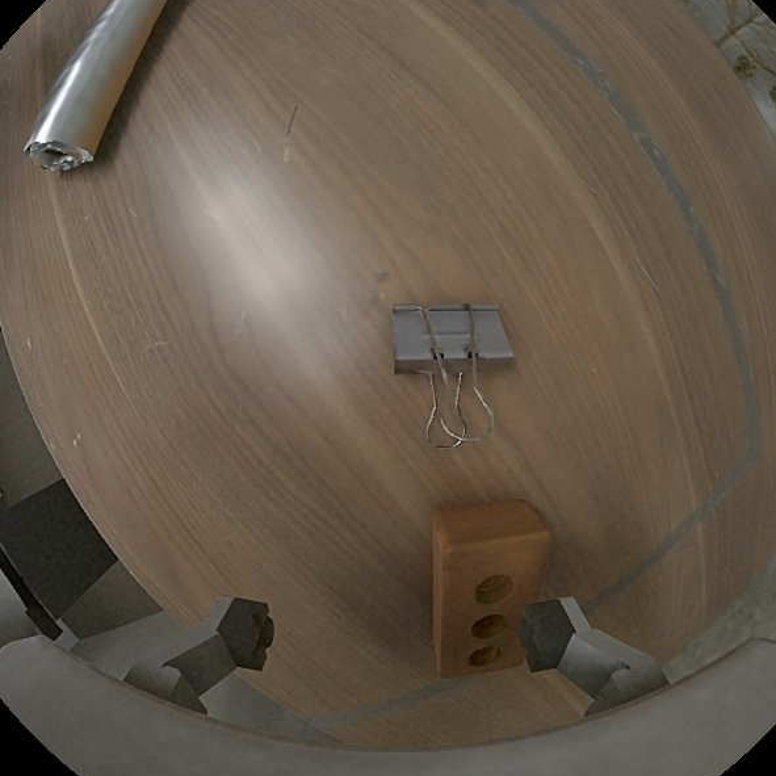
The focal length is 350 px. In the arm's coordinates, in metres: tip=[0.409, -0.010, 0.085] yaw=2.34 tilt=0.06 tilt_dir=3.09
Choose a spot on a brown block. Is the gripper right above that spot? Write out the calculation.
Brown block: at (493, 594)
Where the gripper would land: (389, 493)
Offset right in the picture ~ 0.052 m
Offset up in the picture ~ -0.048 m
Picture right, in the arm's axes = (cos(yaw), sin(yaw)) = (cos(2.34), sin(2.34)) = (-0.696, 0.718)
Picture up, in the arm's axes = (-sin(yaw), cos(yaw)) = (-0.718, -0.696)
Move = offset right * picture right + offset up * picture up = 0.052 * (-0.696, 0.718) + (-0.048) * (-0.718, -0.696) = (-0.002, 0.071) m
Goal = tip + move = (0.409, -0.010) + (-0.002, 0.071) = (0.407, 0.061) m
Length of the move = sqrt((-0.002)**2 + 0.071**2) = 0.071 m
Lined up (within 0.02 m)? 0.071 >= 0.02, so no
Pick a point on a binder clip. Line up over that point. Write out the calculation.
Binder clip: at (451, 338)
Where the gripper would land: (389, 493)
Offset right in the picture ~ 0.027 m
Offset up in the picture ~ 0.082 m
Picture right, in the arm's axes = (cos(yaw), sin(yaw)) = (cos(2.34), sin(2.34)) = (-0.696, 0.718)
Picture up, in the arm's axes = (-sin(yaw), cos(yaw)) = (-0.718, -0.696)
Move = offset right * picture right + offset up * picture up = 0.027 * (-0.696, 0.718) + 0.082 * (-0.718, -0.696) = (-0.078, -0.038) m
Goal = tip + move = (0.409, -0.010) + (-0.078, -0.038) = (0.331, -0.048) m
Length of the move = sqrt((-0.078)**2 + (-0.038)**2) = 0.087 m
Lined up to begin with (within 0.02 m)? 0.087 >= 0.02, so no
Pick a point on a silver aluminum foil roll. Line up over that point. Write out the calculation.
Silver aluminum foil roll: at (75, 139)
Where the gripper would land: (389, 493)
Offset right in the picture ~ -0.190 m
Offset up in the picture ~ 0.210 m
Picture right, in the arm's axes = (cos(yaw), sin(yaw)) = (cos(2.34), sin(2.34)) = (-0.696, 0.718)
Picture up, in the arm's axes = (-sin(yaw), cos(yaw)) = (-0.718, -0.696)
Move = offset right * picture right + offset up * picture up = -0.190 * (-0.696, 0.718) + 0.210 * (-0.718, -0.696) = (-0.019, -0.283) m
Goal = tip + move = (0.409, -0.010) + (-0.019, -0.283) = (0.390, -0.293) m
Length of the move = sqrt((-0.019)**2 + (-0.283)**2) = 0.284 m
Lined up to begin with (within 0.02 m)? 0.284 >= 0.02, so no
